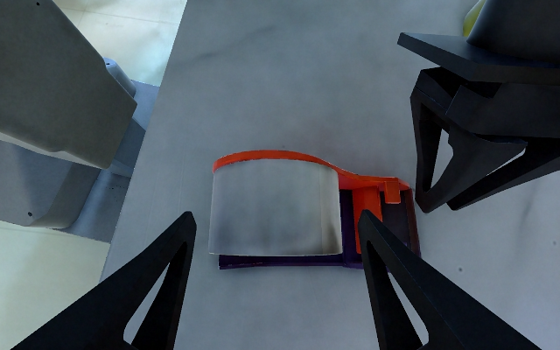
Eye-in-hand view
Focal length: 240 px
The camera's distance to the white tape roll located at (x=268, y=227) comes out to 12.1 cm.
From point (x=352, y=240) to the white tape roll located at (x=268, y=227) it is 10.9 cm.
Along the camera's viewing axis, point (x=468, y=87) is 10.4 cm out.
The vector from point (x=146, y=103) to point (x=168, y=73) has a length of 63.4 cm.
